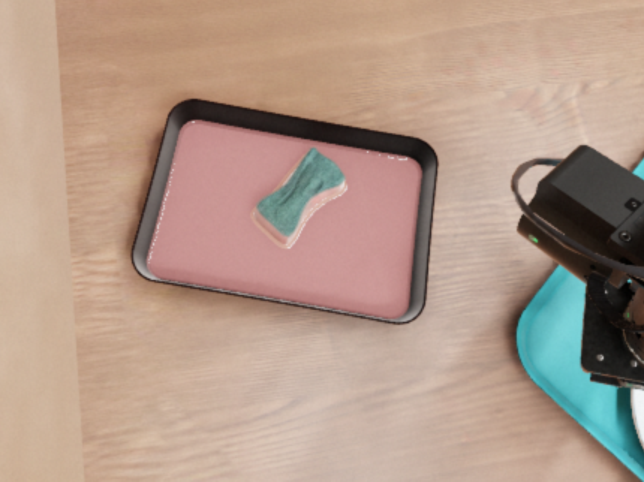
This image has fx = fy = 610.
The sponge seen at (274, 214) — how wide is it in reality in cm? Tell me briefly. Around 4.7 centimeters, I'd say.
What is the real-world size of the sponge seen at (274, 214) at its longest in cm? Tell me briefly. 9.9 centimeters or so.
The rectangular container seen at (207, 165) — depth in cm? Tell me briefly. About 61.4 centimeters from the camera.
